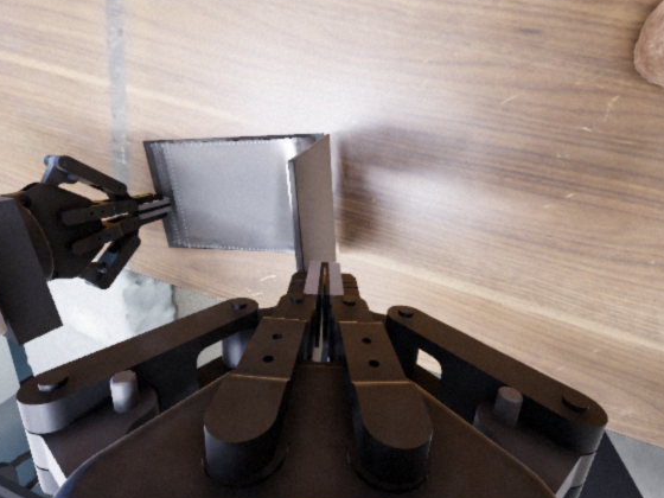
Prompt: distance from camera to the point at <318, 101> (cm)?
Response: 30.9cm.

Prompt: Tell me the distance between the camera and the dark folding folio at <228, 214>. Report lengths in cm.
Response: 35.6cm.

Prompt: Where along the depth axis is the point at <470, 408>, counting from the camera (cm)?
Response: 8.9cm.

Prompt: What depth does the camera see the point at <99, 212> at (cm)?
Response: 30.4cm.

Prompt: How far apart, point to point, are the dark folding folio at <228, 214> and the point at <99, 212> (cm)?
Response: 11.2cm.

